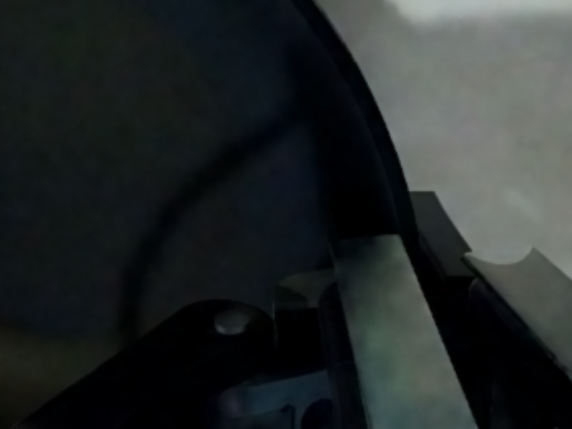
The distance between the lens and point (343, 408) is 9.9 centimeters.
Point (261, 231) appears at a camera distance of 21.1 centimeters.
The picture puts point (78, 371) at a depth of 23.2 centimeters.
The distance from the camera to point (230, 245) comes out to 21.6 centimeters.
The estimated depth of point (521, 306) from the camera is 11.0 centimeters.
In this image, the depth of point (107, 401) is roughly 10.6 centimeters.
